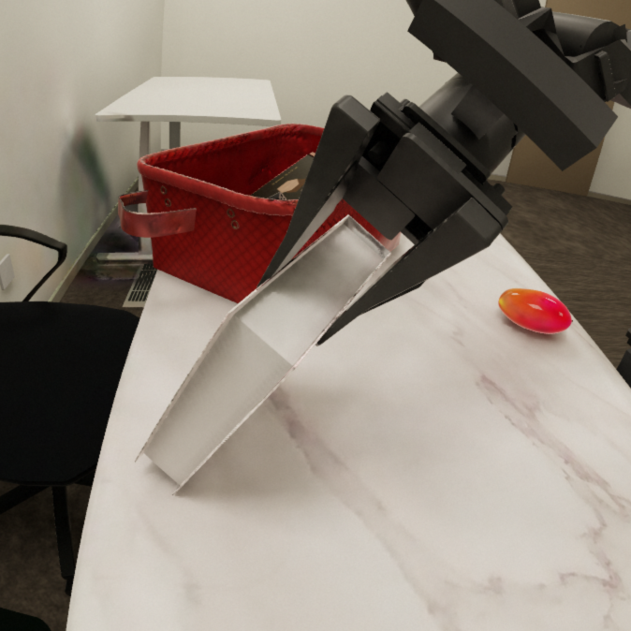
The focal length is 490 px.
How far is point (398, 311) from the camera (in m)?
0.65
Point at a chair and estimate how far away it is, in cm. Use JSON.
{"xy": [51, 401], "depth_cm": 77.4}
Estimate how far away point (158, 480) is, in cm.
37.7
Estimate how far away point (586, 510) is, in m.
0.40
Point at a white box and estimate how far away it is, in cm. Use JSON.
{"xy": [243, 381], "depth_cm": 26.8}
